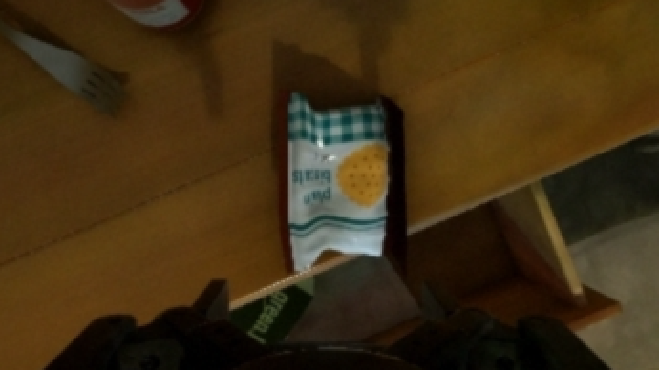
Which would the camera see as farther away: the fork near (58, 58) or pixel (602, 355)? Pixel (602, 355).
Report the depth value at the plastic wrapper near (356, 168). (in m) 0.247 meters.
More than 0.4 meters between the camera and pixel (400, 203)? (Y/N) N.
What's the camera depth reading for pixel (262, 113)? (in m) 0.267 meters.
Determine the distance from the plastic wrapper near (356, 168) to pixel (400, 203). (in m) 0.039 meters.
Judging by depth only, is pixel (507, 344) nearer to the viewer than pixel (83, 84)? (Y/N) Y.
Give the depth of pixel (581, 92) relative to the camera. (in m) 0.276 meters.
